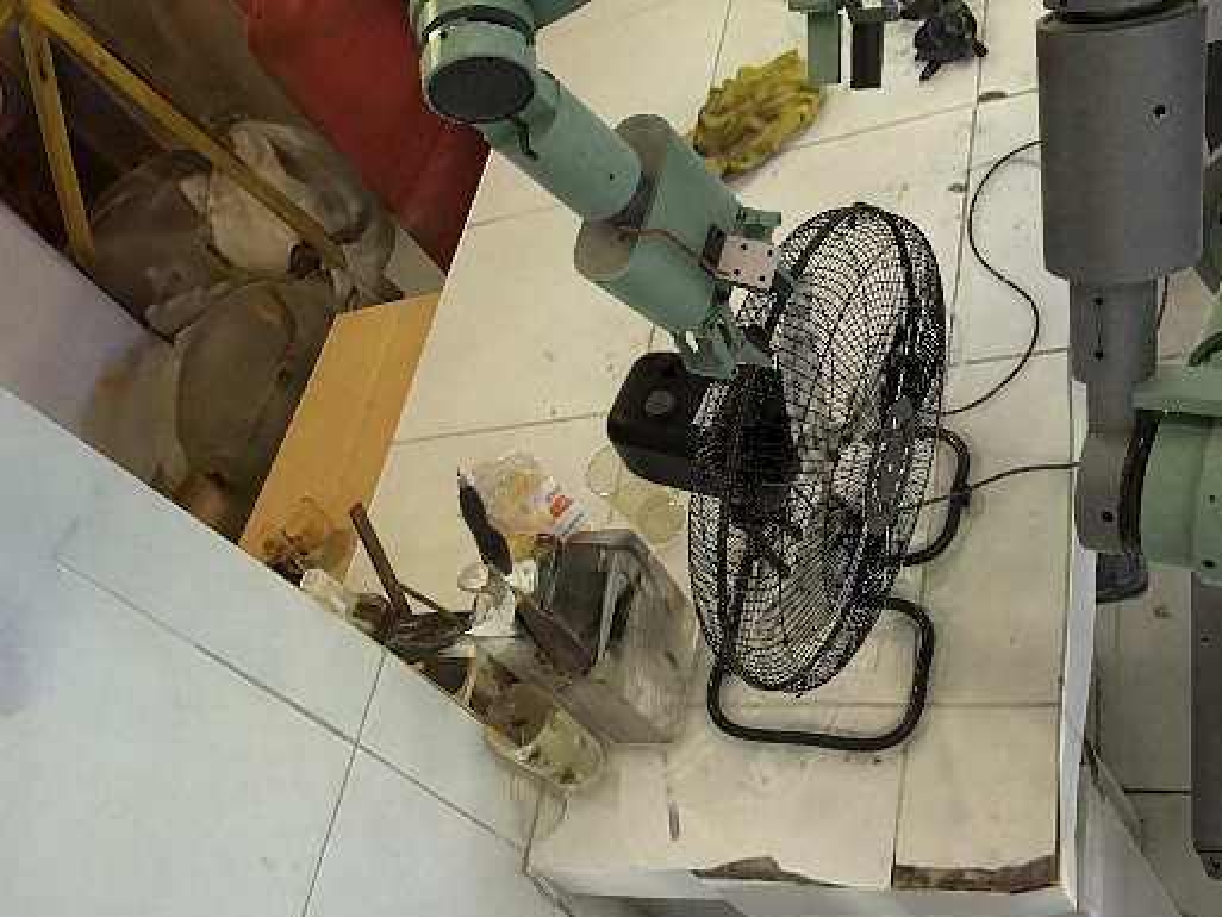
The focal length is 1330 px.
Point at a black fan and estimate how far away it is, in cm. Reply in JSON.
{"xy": [663, 432], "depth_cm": 113.2}
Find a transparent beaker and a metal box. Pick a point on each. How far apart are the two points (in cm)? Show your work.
Transparent beaker: at (532, 725), depth ≈ 140.1 cm
Metal box: at (651, 684), depth ≈ 132.5 cm
Offset in the image plane ≈ 13.3 cm
Depth offset = 140.1 - 132.5 = 7.6 cm
Total distance = √(offset in the image plane² + depth offset²) = √(13.3² + 7.6²) = 15.3 cm
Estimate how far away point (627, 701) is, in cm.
129.4
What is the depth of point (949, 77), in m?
1.69
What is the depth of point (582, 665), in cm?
123.9
